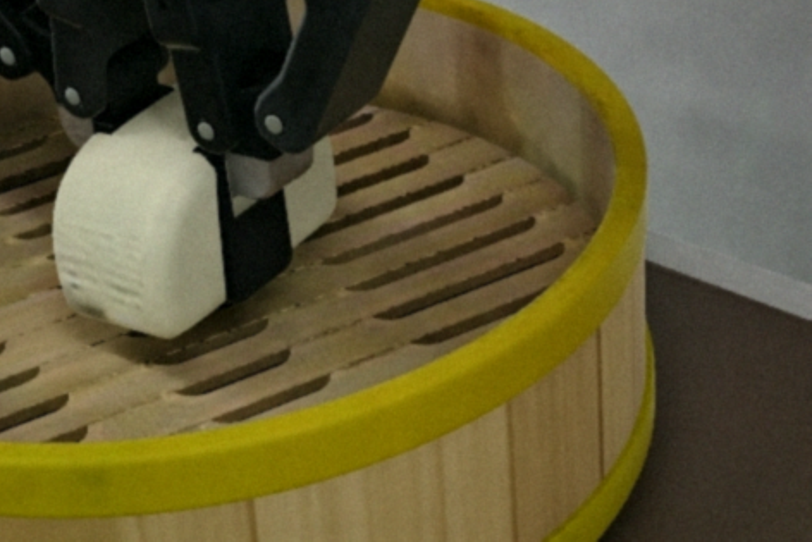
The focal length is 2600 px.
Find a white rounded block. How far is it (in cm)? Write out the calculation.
Location: (164, 221)
Endpoints: (127, 122), (144, 333)
Size in pixels = sqrt((144 - 127)^2 + (333 - 122)^2) = 212 px
True size ≈ 4.6 cm
Distance from the camera = focal length * true size / size in pixels = 2600 * 4.6 / 212 = 56.4 cm
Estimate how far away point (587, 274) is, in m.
0.518
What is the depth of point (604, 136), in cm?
58.1
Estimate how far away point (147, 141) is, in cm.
55.4
